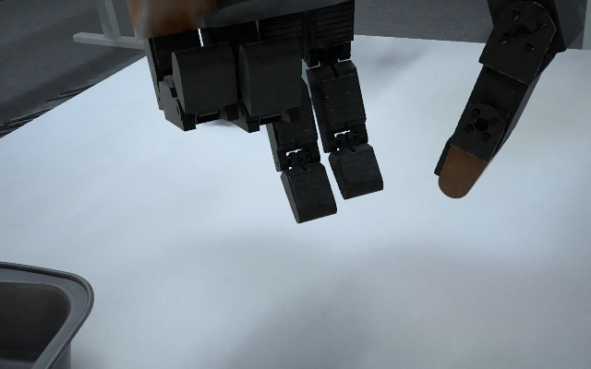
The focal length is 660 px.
the spot at pixel column 196, row 80 depth	26.7 centimeters.
depth reading for the spot at pixel column 249, row 158	65.4 centimeters.
range to the spot at pixel column 120, row 116	78.4 centimeters.
the spot at pixel column 215, row 169 observed depth	64.3 centimeters.
the spot at pixel column 100, row 193 distance to camera	63.0 centimeters.
